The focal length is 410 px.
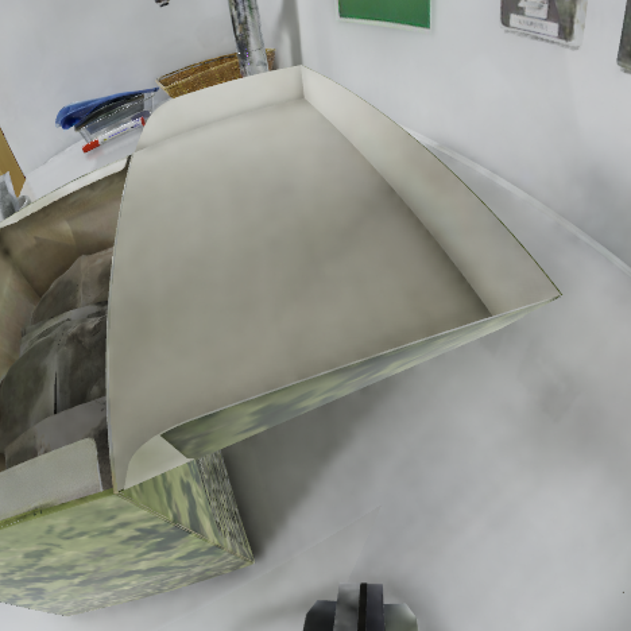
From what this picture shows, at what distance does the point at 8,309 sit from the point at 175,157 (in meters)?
0.172

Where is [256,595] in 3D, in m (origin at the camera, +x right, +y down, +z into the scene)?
(-0.035, 0.138, 0.174)

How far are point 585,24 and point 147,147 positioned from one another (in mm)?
336

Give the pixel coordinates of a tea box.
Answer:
(236,227)

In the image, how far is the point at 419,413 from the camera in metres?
0.230

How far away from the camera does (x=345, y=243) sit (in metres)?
0.161

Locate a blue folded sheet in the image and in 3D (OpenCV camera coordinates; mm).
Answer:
[76, 112], at (-474, -408, 662)

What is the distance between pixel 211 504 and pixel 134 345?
0.281 feet

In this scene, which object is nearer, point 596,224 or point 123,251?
point 123,251

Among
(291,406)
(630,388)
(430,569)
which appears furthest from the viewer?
(630,388)

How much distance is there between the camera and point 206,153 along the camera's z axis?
23.6 cm

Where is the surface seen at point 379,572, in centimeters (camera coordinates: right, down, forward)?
(2.8, 12.4, 17.2)

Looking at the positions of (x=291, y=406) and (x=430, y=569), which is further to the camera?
(x=430, y=569)

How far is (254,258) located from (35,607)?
8.43 inches

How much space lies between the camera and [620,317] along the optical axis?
253 mm

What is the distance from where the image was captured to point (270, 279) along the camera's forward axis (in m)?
0.150

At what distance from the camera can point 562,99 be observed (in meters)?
0.275

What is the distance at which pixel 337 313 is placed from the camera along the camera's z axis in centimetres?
13.7

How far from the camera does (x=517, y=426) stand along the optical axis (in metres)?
0.212
